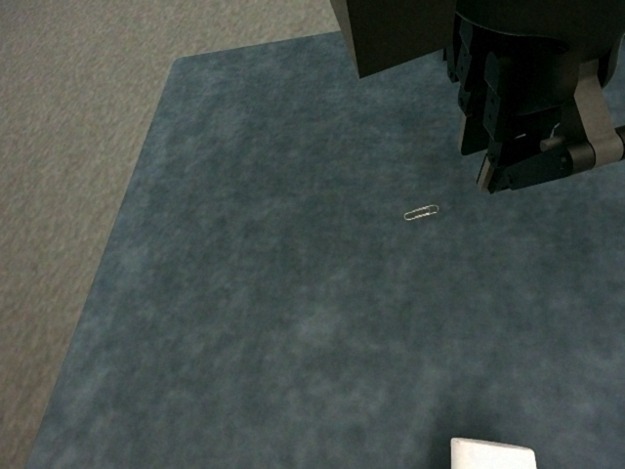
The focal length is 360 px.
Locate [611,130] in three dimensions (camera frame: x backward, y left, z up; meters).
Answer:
(-0.125, -0.104, 0.036)

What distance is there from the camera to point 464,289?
0.260 meters

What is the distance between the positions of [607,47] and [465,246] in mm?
173

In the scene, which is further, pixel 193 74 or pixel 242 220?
pixel 193 74

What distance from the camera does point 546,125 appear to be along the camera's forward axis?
0.170 m

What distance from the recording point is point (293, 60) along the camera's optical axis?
1.359 feet

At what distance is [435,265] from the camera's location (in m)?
0.273

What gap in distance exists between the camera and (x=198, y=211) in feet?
1.159

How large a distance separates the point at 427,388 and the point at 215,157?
0.959 feet

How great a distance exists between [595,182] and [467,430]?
0.204 meters

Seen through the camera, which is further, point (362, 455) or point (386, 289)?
point (386, 289)

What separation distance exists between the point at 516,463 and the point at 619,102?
29.2 cm

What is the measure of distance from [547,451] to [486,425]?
3.3 cm

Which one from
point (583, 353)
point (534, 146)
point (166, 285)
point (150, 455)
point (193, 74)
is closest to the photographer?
point (534, 146)

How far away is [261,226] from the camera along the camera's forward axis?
328 millimetres

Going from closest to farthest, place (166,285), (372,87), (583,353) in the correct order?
(583,353), (166,285), (372,87)

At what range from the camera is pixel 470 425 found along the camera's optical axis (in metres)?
0.225

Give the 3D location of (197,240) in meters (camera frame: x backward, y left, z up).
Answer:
(-0.338, 0.108, -0.006)

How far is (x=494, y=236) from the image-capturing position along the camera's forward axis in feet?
0.888

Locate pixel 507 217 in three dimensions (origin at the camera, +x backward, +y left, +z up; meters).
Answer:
(-0.275, -0.149, 0.013)

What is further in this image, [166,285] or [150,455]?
[166,285]

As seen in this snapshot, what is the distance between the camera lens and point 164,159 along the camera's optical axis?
0.397m

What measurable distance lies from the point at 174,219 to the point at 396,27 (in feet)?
1.035
